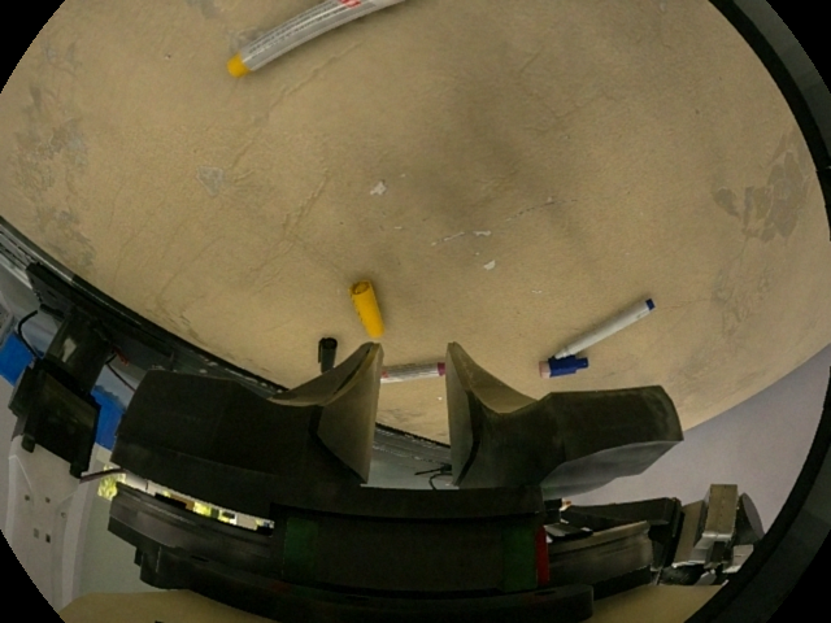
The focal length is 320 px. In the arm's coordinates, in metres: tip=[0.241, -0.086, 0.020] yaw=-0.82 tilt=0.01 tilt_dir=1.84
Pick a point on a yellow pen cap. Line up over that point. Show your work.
Yellow pen cap: at (372, 313)
Going straight down, the gripper lands at: (414, 272)
Gap right in the picture ≈ -0.025 m
Gap up in the picture ≈ -0.022 m
Picture right, in the arm's axes = (cos(yaw), sin(yaw)) = (cos(-0.82), sin(-0.82)) = (0.682, -0.731)
Picture up, in the arm's axes = (-sin(yaw), cos(yaw)) = (0.731, 0.682)
Move = gap right × picture right + gap up × picture up = -0.025 × (0.682, -0.731) + (-0.022) × (0.731, 0.682) = (-0.033, 0.003) m
New position = tip + move = (0.241, -0.086) + (-0.033, 0.003) = (0.208, -0.083) m
Length of the move = √((-0.033)² + 0.003²) = 0.033 m
Lined up already (within 0.02 m)? 0.033 ≥ 0.02, so no
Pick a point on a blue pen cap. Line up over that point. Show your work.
Blue pen cap: at (561, 369)
Going straight down, the gripper lands at: (414, 272)
Gap right in the picture ≈ 0.110 m
Gap up in the picture ≈ -0.084 m
Picture right, in the arm's axes = (cos(yaw), sin(yaw)) = (cos(-0.82), sin(-0.82)) = (0.682, -0.731)
Picture up, in the arm's axes = (-sin(yaw), cos(yaw)) = (0.731, 0.682)
Move = gap right × picture right + gap up × picture up = 0.110 × (0.682, -0.731) + (-0.084) × (0.731, 0.682) = (0.014, -0.138) m
New position = tip + move = (0.241, -0.086) + (0.014, -0.138) = (0.255, -0.224) m
Length of the move = √(0.014² + (-0.138)²) = 0.139 m
Lined up already (within 0.02 m)? 0.139 ≥ 0.02, so no
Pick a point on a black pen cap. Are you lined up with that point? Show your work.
Black pen cap: at (327, 349)
Going straight down, the gripper lands at: (414, 272)
Gap right in the picture ≈ -0.060 m
Gap up in the picture ≈ -0.060 m
Picture right, in the arm's axes = (cos(yaw), sin(yaw)) = (cos(-0.82), sin(-0.82)) = (0.682, -0.731)
Picture up, in the arm's axes = (-sin(yaw), cos(yaw)) = (0.731, 0.682)
Move = gap right × picture right + gap up × picture up = -0.060 × (0.682, -0.731) + (-0.060) × (0.731, 0.682) = (-0.085, 0.003) m
New position = tip + move = (0.241, -0.086) + (-0.085, 0.003) = (0.156, -0.083) m
Length of the move = √((-0.085)² + 0.003²) = 0.085 m
Lined up (within 0.02 m)? 0.085 ≥ 0.02, so no
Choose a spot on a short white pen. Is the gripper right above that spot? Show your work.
Short white pen: at (595, 334)
Going straight down, the gripper lands at: (414, 272)
Gap right in the picture ≈ 0.125 m
Gap up in the picture ≈ -0.047 m
Picture right, in the arm's axes = (cos(yaw), sin(yaw)) = (cos(-0.82), sin(-0.82)) = (0.682, -0.731)
Picture up, in the arm's axes = (-sin(yaw), cos(yaw)) = (0.731, 0.682)
Move = gap right × picture right + gap up × picture up = 0.125 × (0.682, -0.731) + (-0.047) × (0.731, 0.682) = (0.051, -0.123) m
New position = tip + move = (0.241, -0.086) + (0.051, -0.123) = (0.292, -0.209) m
Length of the move = √(0.051² + (-0.123)²) = 0.133 m
Lined up (within 0.02 m)? 0.133 ≥ 0.02, so no
